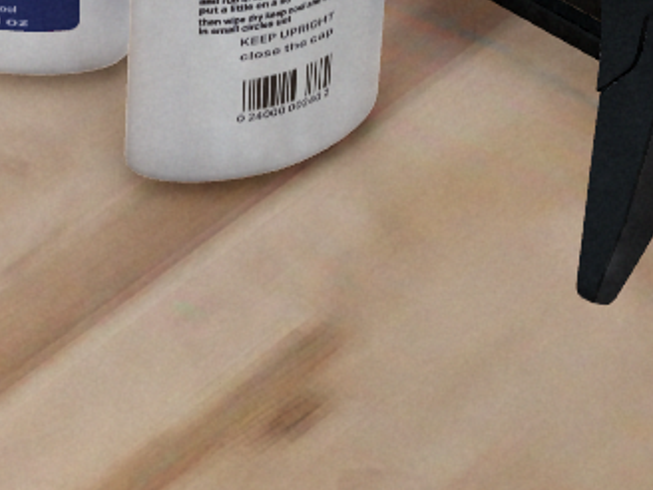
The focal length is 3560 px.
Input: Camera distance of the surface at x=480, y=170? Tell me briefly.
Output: Depth: 89.7 centimeters.
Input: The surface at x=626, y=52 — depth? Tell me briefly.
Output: Close to 58.5 centimeters.
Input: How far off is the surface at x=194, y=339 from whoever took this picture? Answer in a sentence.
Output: It's 84.6 centimeters away.
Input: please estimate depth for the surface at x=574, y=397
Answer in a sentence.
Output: It's roughly 83.9 centimeters from the lens.
